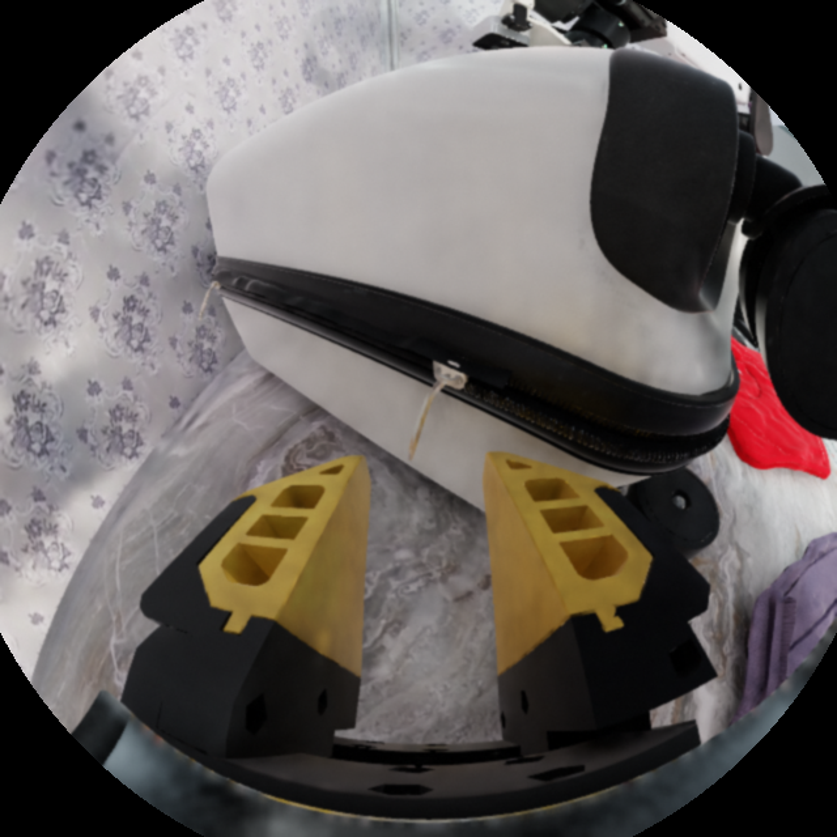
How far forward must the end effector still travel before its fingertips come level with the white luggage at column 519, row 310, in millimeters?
11 mm.
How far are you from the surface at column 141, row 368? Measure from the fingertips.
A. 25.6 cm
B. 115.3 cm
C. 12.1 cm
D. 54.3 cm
A
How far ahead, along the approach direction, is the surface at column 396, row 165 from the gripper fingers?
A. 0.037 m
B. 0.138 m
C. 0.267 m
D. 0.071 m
A
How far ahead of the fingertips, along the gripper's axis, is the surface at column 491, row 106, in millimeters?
15 mm.
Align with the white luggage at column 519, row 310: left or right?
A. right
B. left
A
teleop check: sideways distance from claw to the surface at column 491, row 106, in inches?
Right: 0.6 in.
